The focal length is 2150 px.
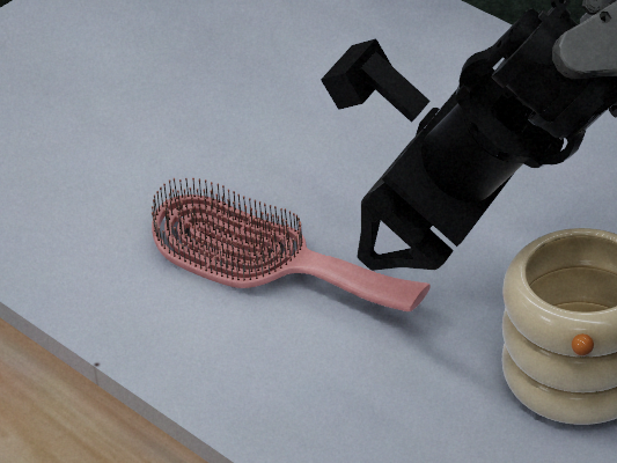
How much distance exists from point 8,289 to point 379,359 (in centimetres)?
28.2

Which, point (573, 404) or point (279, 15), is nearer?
point (573, 404)

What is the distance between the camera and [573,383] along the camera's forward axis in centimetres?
139.8

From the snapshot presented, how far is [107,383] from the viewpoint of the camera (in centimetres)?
150.1

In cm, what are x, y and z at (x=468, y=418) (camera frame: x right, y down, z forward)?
(10.7, 12.6, 144.3)

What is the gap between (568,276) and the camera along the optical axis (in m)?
1.468

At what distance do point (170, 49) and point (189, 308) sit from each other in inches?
12.46

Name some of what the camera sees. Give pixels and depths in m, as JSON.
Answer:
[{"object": "pink hairbrush", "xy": [362, 283], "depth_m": 1.515}, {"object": "cream ringed cup", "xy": [559, 373], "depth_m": 1.396}]

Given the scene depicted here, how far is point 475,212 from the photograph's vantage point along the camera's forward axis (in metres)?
1.393

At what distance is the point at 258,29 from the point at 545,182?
0.308 m

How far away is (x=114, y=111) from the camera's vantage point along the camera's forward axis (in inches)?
67.70

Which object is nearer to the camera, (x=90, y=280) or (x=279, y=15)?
(x=90, y=280)

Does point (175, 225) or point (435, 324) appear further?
point (175, 225)

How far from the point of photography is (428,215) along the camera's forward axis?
137.6cm

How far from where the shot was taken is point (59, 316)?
5.060 ft

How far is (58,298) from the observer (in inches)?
61.30

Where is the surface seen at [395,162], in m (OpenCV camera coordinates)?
(0.057, -0.045, 1.414)

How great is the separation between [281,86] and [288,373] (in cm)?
32.7
